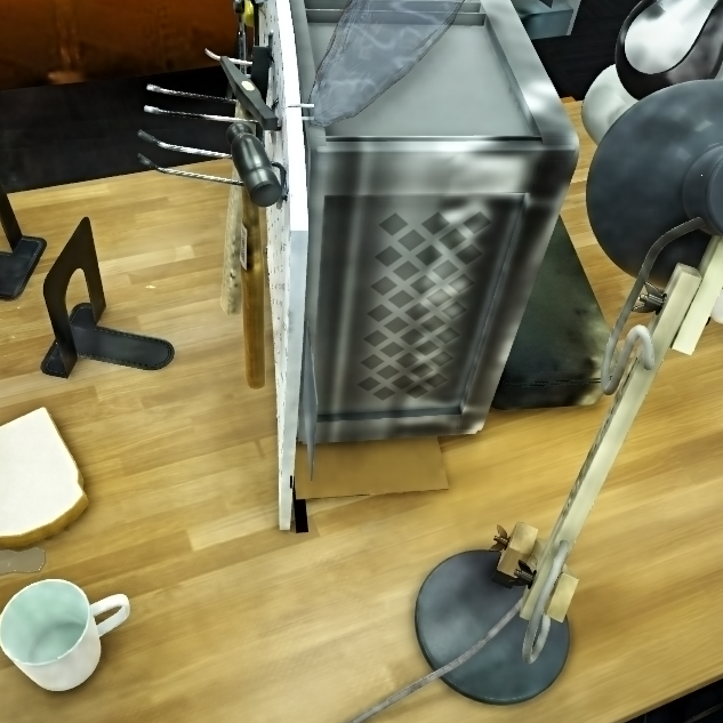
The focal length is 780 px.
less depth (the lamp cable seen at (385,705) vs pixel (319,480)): The lamp cable seen at (385,705).
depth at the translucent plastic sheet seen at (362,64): 62.7 centimetres.
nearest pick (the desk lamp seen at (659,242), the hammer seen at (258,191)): The desk lamp.
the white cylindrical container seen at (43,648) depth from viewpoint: 71.1 centimetres.
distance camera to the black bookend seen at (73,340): 90.3 centimetres.
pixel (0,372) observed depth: 90.7 centimetres.
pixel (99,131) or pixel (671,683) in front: Pixel (671,683).
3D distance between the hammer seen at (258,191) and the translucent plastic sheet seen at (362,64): 14.2 centimetres.
